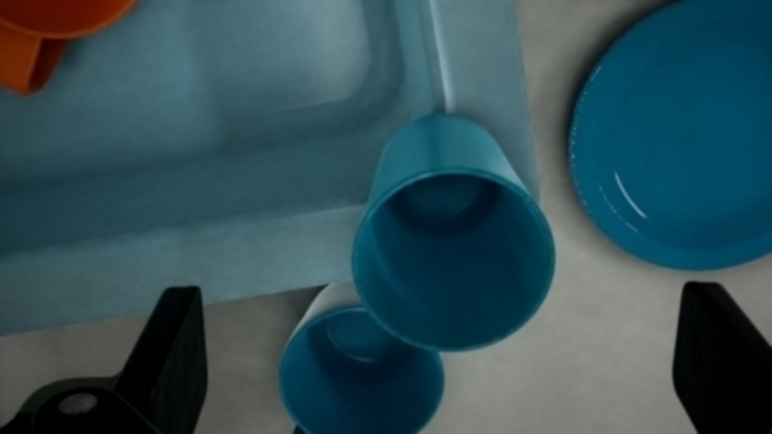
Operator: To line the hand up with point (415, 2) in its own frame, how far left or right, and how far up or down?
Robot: left by 0.3 cm, then up by 4.7 cm
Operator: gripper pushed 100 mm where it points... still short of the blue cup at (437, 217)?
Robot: no
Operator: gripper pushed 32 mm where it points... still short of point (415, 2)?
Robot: yes
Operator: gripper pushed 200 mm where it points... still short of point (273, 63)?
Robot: no
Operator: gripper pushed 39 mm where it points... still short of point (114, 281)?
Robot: yes
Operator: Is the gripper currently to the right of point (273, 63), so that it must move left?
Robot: yes
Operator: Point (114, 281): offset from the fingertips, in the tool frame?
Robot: left by 8.3 cm, then down by 2.7 cm, then forward by 6.7 cm
